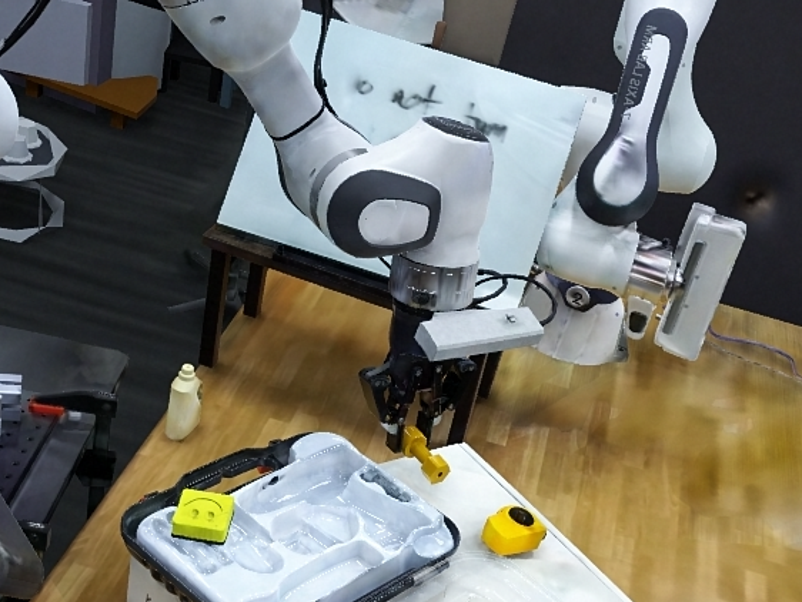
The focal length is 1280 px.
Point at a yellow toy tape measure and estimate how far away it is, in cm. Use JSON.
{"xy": [514, 524], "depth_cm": 134.9}
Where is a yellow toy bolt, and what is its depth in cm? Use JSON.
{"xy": [411, 450], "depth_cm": 138.8}
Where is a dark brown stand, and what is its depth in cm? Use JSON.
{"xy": [223, 236], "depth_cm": 162.5}
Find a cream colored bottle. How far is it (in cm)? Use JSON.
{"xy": [189, 410], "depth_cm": 156.7}
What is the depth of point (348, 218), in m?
1.186
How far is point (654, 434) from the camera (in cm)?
183.6
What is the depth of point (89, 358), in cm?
168.0
